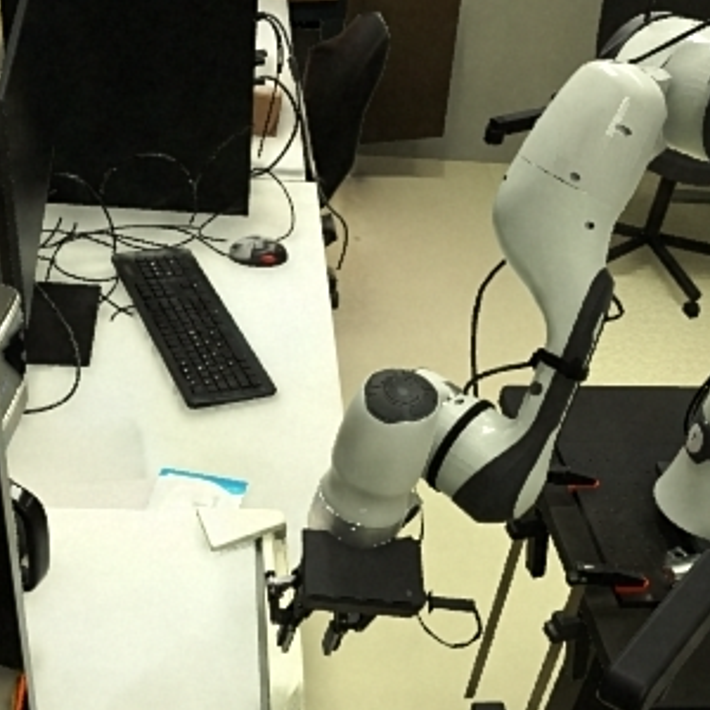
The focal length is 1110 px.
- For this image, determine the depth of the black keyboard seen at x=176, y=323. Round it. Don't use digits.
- one hundred ninety-three centimetres
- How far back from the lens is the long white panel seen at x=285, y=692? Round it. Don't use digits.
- one hundred eighteen centimetres
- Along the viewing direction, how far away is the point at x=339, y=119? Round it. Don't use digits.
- two hundred seventy-nine centimetres
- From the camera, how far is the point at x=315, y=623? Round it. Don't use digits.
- two hundred thirty-seven centimetres
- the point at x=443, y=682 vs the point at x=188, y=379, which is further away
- the point at x=443, y=682
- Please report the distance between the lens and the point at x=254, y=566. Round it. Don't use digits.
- one hundred thirty-three centimetres
